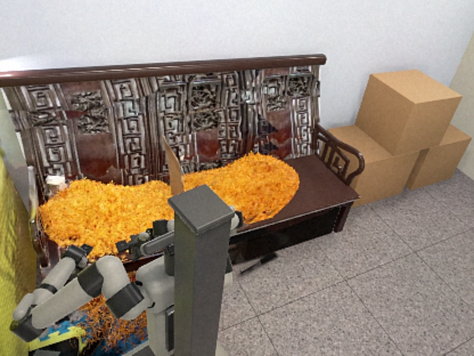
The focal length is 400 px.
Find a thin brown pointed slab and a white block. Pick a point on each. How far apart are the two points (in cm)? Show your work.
Thin brown pointed slab: at (177, 175), depth ≈ 198.4 cm
White block: at (54, 184), depth ≈ 196.3 cm
Offset in the image plane ≈ 60.5 cm
Depth offset = 198.4 − 196.3 = 2.1 cm
Distance = √(offset in the image plane² + depth offset²) = √(60.5² + 2.1²) = 60.5 cm
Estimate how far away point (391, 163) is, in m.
2.836
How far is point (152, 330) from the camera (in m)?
1.317
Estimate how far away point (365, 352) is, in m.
2.041
